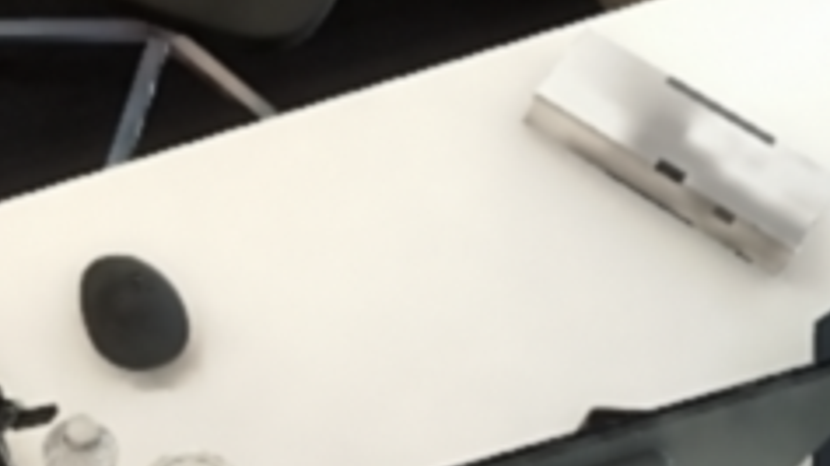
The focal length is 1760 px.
the long box real width - 0.12 metres.
the long box longest dimension - 0.30 metres.
the long box depth from viewpoint - 1.74 metres.
